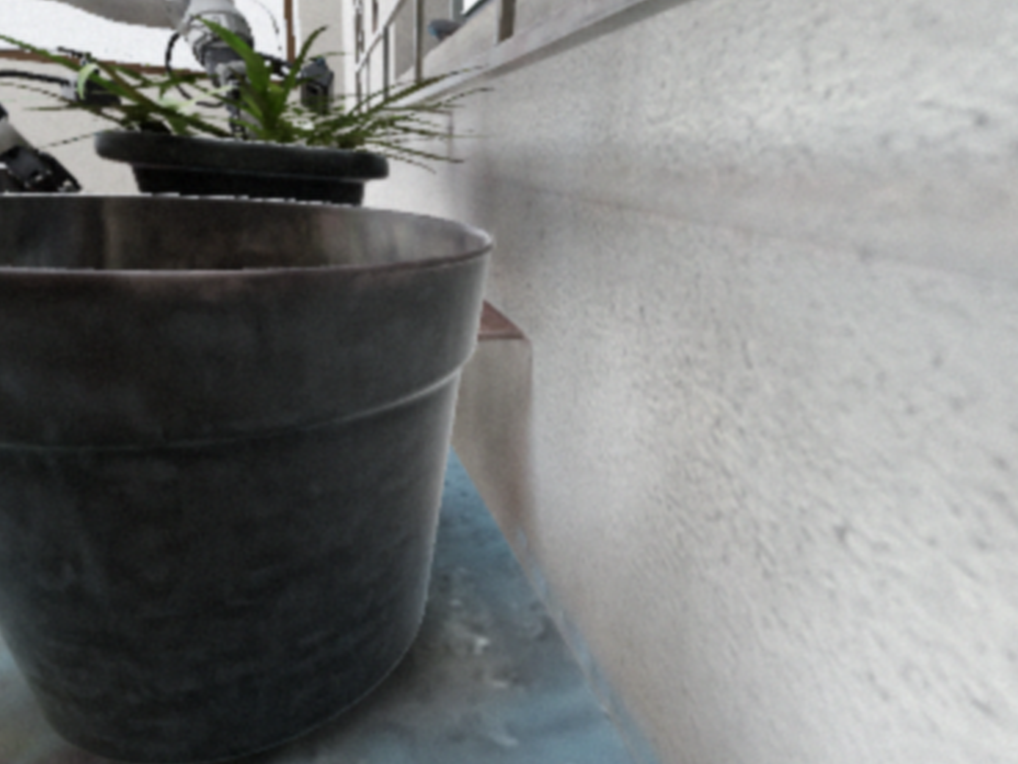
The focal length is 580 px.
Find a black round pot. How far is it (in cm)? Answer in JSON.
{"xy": [288, 406], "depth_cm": 11.5}
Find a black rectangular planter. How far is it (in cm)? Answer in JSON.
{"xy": [147, 155], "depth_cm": 35.9}
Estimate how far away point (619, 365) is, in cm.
36.9
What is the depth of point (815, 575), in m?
0.23
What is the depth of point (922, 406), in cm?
18.1
